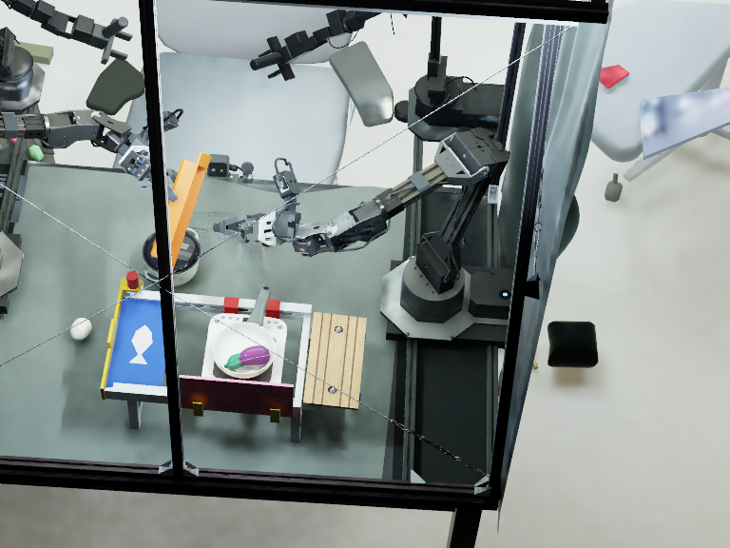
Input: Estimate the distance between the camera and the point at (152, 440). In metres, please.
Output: I'd say 3.33 m.
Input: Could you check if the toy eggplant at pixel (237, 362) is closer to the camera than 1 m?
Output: Nope.
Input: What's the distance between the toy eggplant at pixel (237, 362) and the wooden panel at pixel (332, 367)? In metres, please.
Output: I'd say 0.19 m.
